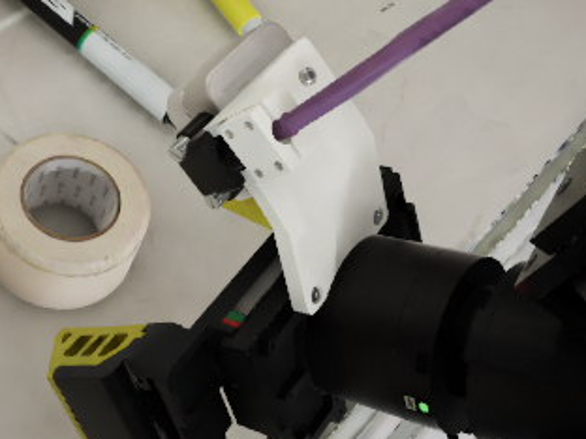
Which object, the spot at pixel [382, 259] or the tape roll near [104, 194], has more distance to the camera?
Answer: the tape roll near [104, 194]
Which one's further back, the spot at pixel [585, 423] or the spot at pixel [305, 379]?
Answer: the spot at pixel [305, 379]
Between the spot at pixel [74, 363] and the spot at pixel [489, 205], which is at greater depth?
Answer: the spot at pixel [489, 205]
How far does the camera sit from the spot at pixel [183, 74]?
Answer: 51.1 centimetres
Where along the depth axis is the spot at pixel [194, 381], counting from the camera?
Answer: 29.9 centimetres
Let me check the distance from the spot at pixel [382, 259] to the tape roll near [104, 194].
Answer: 16.5 centimetres
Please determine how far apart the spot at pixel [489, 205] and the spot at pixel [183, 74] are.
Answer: 18.1 centimetres
